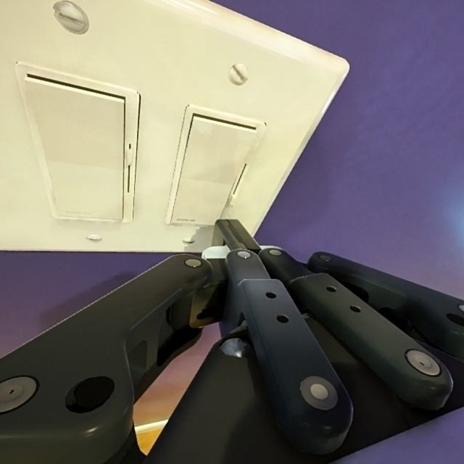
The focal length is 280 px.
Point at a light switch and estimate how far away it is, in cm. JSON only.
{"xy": [207, 151], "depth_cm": 11.1}
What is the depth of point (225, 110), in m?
0.103
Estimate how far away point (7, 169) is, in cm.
10.0
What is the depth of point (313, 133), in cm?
12.7
